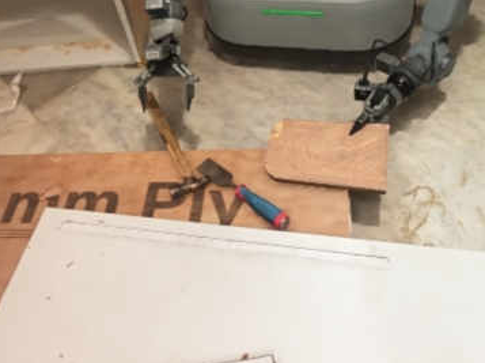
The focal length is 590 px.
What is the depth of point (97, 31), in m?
1.897
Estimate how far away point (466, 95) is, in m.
1.485
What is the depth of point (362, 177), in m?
1.186
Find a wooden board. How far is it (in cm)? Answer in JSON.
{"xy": [332, 151], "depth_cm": 124.3}
